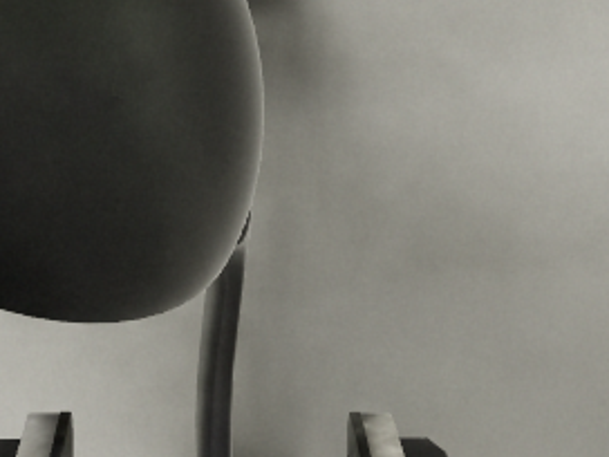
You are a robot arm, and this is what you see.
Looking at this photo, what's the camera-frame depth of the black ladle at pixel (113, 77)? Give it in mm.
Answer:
159 mm
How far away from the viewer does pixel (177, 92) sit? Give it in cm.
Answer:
16.7 cm
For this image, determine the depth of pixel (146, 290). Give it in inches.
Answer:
6.8 in
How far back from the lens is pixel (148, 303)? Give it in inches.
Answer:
6.9 in
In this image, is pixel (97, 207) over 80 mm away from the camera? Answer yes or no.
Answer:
Yes
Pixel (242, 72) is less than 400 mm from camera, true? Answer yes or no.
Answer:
Yes
